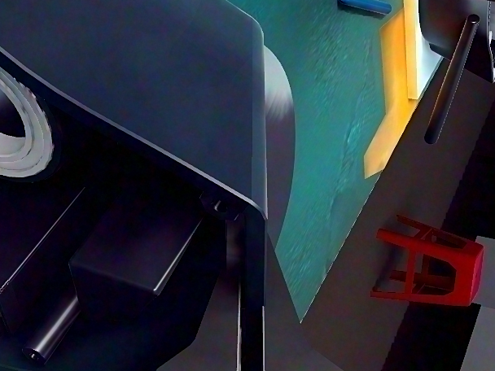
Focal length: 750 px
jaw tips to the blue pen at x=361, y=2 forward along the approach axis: 35.2 centimeters
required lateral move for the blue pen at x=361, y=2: right
